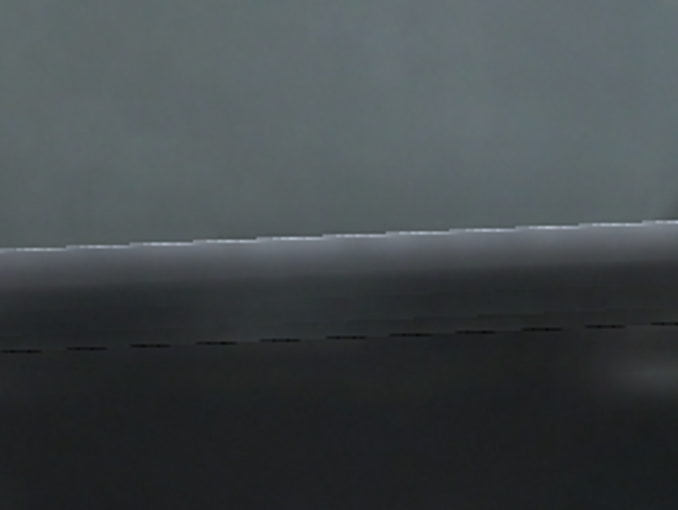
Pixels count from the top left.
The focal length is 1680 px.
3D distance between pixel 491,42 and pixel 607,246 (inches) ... 2.1
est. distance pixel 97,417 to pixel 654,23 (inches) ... 2.7
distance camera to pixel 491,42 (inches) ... 5.2
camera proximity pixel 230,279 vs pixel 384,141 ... pixel 230,279
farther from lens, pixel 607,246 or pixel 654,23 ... pixel 654,23
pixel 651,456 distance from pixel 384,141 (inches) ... 2.3
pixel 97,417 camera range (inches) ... 3.2
